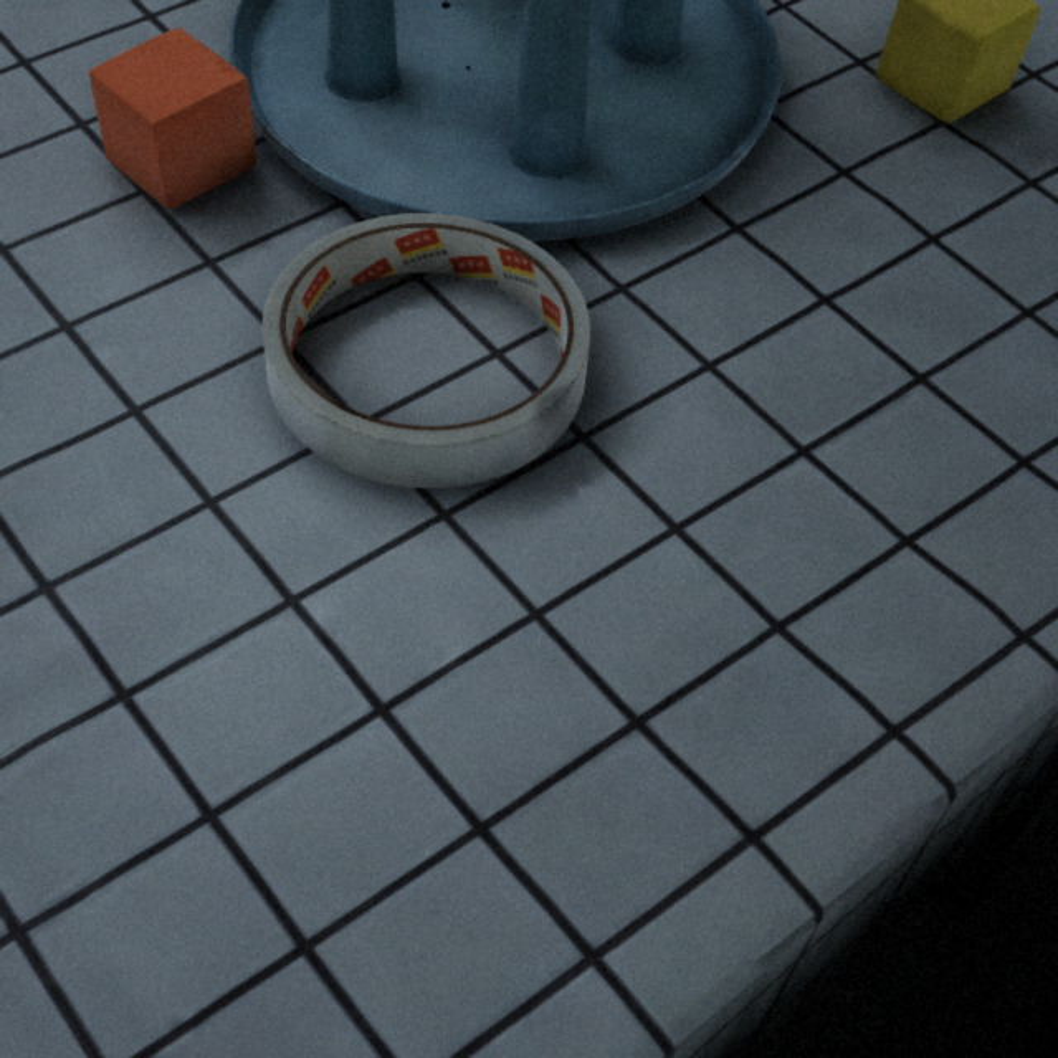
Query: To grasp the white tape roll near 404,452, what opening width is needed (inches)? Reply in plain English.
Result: The estimated width of the white tape roll near 404,452 is 3.4 inches.
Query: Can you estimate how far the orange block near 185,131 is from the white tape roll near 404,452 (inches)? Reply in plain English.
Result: A string stretched from the white tape roll near 404,452 to the orange block near 185,131 would measure 5.1 inches.
